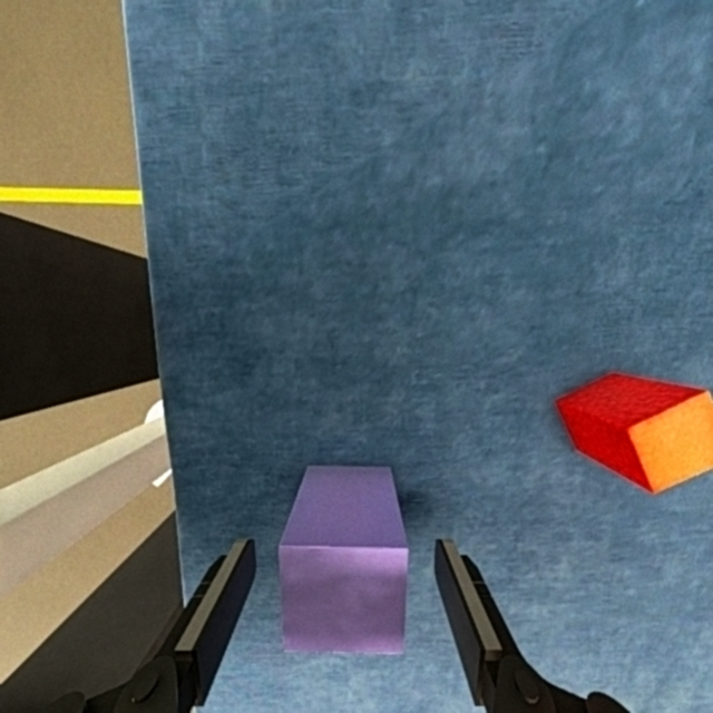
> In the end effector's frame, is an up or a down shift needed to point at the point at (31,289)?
Up
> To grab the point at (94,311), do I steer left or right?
Left
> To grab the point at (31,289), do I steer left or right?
Left
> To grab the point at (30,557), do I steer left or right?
Left
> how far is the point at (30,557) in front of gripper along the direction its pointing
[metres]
0.123 m
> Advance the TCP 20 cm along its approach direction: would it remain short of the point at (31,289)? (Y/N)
N
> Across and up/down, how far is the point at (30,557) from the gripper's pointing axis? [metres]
0.369 m left and 0.157 m down
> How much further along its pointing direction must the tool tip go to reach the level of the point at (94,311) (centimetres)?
10.9 cm
